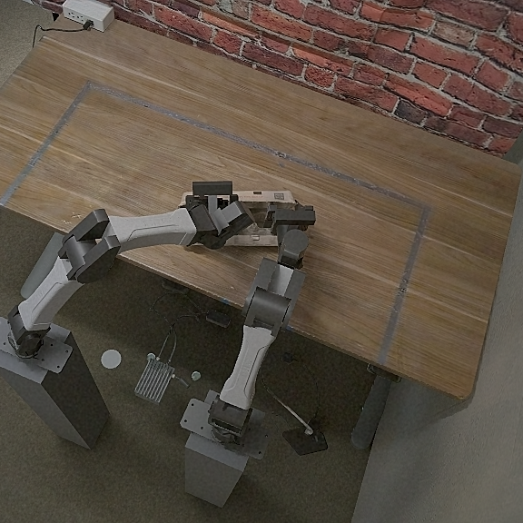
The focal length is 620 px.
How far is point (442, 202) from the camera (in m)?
1.721
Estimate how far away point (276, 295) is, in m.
1.173
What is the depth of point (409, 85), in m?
1.747
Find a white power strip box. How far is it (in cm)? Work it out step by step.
Position in the image: (91, 8)
Endpoints: (64, 2), (112, 21)
Size in the image = √((112 − 64)² + (21 − 2)²) = 52 px
Physical size ≈ 15.1 cm
Distance from the camera = focal length × physical size ÷ size in the image = 620 × 15.1 ÷ 52 = 180.0 cm
